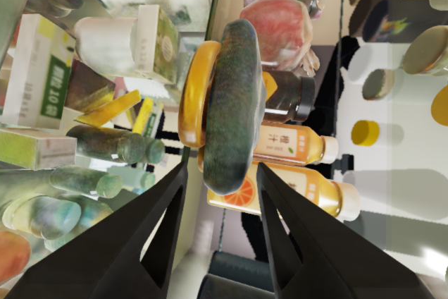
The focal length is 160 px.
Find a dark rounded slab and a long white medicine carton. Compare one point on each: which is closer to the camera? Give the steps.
Dark rounded slab: at (239, 38), depth: about 11.8 cm
Long white medicine carton: at (44, 59), depth: about 21.1 cm
Comparison: 11.8 < 21.1
Answer: dark rounded slab
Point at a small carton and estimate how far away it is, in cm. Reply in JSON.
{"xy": [1, 142], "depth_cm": 18.2}
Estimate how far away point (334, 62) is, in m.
0.282
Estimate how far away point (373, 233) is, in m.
0.232
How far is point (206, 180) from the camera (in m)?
0.104
